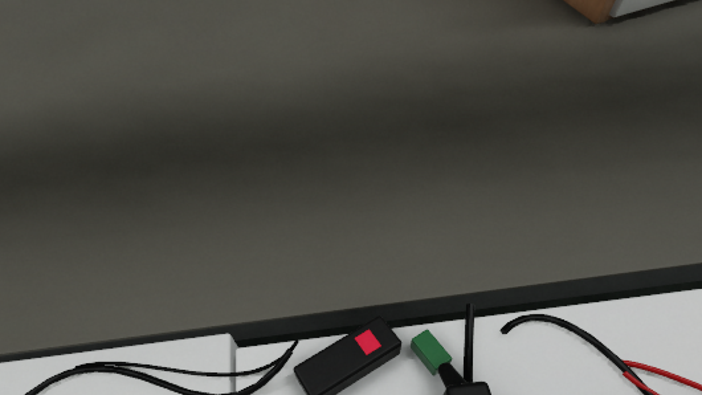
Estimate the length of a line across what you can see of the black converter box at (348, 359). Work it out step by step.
Physical size ≈ 6.1 cm
Edges: (302, 389), (393, 331)
Size in pixels = sqrt((393 - 302)^2 + (389 - 331)^2) = 108 px
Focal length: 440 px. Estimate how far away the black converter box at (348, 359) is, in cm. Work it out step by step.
Depth = focal length * physical size / size in pixels = 440 * 6.1 / 108 = 24.9 cm
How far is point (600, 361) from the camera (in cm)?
24.6
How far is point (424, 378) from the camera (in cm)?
25.1
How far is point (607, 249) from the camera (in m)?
0.278
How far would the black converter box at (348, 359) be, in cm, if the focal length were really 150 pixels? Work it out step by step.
Depth = focal length * physical size / size in pixels = 150 * 6.1 / 108 = 8.5 cm
